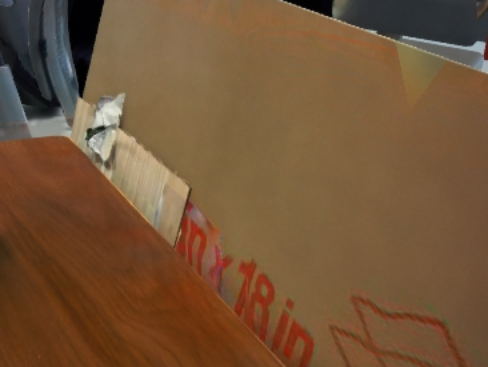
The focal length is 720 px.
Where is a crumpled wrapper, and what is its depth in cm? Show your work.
Pixel: (108, 106)
Endpoints: (95, 151), (111, 97)
Size in the image = √((111 - 95)² + (151 - 97)²) = 56 px
Physical size ≈ 4.9 cm
Depth = focal length · physical size / size in the image = 720 · 4.9 / 56 = 63.0 cm
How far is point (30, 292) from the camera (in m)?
0.41
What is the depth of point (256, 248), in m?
0.42
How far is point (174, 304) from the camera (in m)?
0.41
